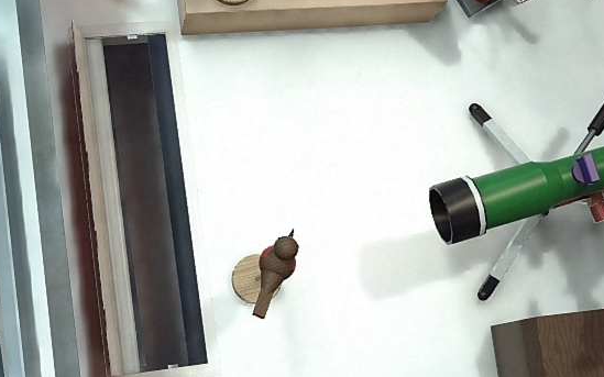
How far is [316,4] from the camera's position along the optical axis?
1.056m

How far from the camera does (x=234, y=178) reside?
41.82 inches

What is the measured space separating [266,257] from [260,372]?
0.175 m

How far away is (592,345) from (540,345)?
0.057 metres

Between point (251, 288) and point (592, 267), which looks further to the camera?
point (592, 267)

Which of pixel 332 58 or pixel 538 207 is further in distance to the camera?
pixel 332 58

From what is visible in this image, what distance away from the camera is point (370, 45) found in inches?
44.53

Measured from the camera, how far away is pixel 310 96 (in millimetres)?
1102

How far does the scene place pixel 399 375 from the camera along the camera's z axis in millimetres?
1052

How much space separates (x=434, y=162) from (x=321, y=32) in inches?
7.81

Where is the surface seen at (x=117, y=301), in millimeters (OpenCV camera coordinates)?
(-195, 120, 1007)

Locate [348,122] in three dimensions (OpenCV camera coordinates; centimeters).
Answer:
(5.3, -7.5, 110.4)

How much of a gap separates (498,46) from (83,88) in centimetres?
49.5

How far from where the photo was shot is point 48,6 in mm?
1061

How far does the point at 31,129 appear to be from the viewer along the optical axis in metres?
0.685

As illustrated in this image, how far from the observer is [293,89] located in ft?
3.607

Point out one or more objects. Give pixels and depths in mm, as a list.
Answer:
- tripod [601,214]: 997 mm
- bird figurine [248,283]: 1029 mm
- scope [469,217]: 918 mm

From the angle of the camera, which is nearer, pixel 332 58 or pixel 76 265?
pixel 76 265
